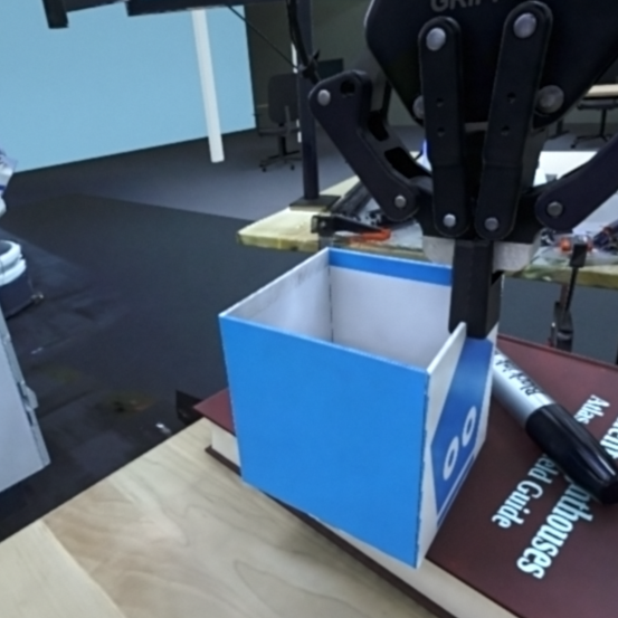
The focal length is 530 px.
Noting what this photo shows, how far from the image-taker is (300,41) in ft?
1.044

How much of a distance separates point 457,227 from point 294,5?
0.201 metres

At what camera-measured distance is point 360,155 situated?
0.195m

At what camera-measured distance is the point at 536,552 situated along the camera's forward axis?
0.216 m

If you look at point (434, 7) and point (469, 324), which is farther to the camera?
point (469, 324)

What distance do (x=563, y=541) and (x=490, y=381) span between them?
7.2cm

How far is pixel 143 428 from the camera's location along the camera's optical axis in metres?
1.827

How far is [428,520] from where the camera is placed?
0.209m

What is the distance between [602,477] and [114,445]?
1.758 meters

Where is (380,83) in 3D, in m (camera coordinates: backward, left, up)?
(-0.196, -0.025, 0.082)

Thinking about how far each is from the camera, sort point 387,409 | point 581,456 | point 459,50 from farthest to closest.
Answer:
point 581,456
point 387,409
point 459,50

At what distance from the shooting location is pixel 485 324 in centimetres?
19.7

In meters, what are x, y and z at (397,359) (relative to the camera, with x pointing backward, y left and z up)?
(-0.286, -0.046, -0.027)

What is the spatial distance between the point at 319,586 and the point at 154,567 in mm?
83

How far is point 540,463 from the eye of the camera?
26.2 cm

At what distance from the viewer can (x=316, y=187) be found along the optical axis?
3.270ft

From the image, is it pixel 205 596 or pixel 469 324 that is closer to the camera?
pixel 469 324
